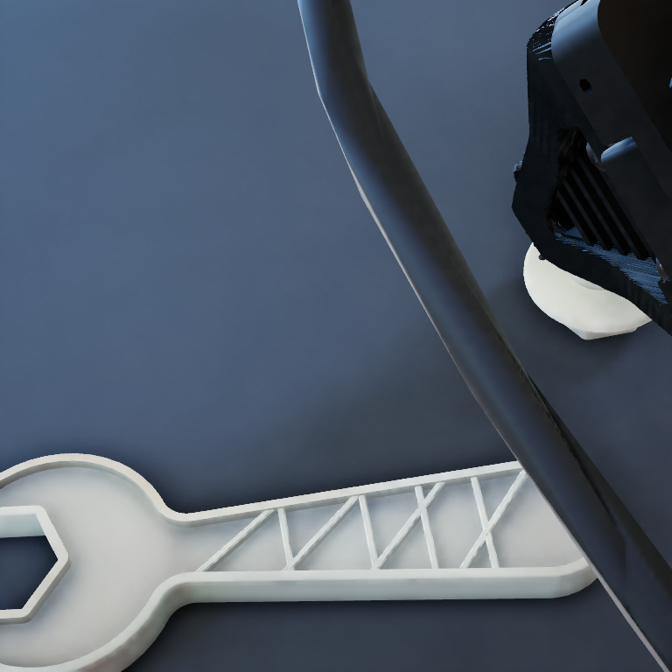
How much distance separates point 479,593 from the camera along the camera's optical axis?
0.884 ft

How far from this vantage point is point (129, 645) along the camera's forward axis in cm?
26.4

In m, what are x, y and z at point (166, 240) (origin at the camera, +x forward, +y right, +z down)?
(0.341, -0.042, -0.024)

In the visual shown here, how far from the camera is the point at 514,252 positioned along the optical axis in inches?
12.95

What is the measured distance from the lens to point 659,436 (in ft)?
0.960

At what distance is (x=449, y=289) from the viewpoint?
14.8 cm

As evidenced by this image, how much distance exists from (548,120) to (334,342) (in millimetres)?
96

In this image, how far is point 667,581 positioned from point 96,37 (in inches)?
11.90

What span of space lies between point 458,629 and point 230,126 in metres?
0.157

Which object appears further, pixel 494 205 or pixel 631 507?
pixel 494 205

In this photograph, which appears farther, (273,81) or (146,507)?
(273,81)

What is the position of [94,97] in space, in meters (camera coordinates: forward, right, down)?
(0.377, -0.066, -0.065)

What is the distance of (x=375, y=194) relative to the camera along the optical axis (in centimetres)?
15.6

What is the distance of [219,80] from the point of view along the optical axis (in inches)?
14.86

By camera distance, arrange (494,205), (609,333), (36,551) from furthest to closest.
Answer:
(494,205) → (609,333) → (36,551)

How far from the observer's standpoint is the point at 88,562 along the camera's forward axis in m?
0.276

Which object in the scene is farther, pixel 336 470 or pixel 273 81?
pixel 273 81

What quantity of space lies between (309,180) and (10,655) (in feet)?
0.470

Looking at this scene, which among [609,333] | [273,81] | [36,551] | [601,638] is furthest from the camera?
[273,81]

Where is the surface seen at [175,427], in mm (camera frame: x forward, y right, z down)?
(304, -35, 20)

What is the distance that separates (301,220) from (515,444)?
0.206 meters

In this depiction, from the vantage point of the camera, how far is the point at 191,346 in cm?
31.8

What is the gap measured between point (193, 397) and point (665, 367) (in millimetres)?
105
